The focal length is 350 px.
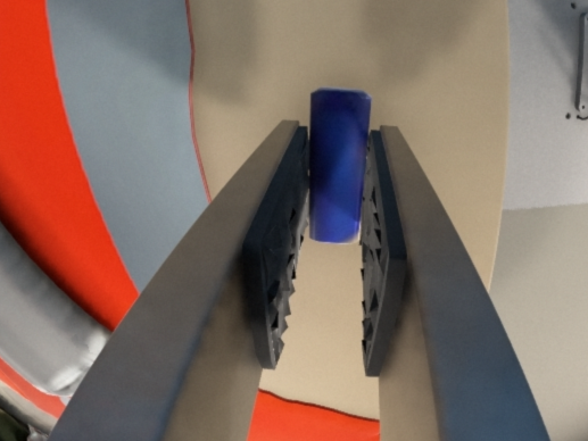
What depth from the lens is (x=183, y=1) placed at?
0.278ft

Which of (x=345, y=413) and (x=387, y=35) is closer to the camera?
(x=387, y=35)

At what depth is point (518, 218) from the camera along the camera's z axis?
896 millimetres

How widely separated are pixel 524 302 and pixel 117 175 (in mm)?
1369

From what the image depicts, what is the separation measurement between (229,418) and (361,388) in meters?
0.169

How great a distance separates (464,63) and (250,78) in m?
0.064

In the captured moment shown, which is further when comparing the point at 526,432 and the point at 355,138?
the point at 355,138

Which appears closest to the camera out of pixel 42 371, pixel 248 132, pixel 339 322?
pixel 248 132

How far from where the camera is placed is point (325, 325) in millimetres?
152

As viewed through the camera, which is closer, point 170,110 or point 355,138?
point 355,138

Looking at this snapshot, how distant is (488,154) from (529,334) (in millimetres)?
1495

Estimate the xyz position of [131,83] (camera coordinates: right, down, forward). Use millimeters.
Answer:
(-54, -43, 99)

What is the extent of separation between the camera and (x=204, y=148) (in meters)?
0.113

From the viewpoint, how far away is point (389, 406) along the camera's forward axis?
0.036 metres

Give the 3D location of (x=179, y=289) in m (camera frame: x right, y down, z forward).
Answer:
(-0.010, 0.006, 0.030)

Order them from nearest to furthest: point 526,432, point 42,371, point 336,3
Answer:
1. point 526,432
2. point 336,3
3. point 42,371

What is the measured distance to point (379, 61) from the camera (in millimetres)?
90

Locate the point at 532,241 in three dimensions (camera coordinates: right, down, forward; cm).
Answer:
(76.3, 8.0, 93.0)

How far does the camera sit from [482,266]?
0.402ft

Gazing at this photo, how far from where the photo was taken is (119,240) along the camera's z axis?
0.136 metres

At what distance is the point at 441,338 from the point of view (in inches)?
0.95

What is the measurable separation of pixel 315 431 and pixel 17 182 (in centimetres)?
23.1

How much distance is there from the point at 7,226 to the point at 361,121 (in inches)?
7.72
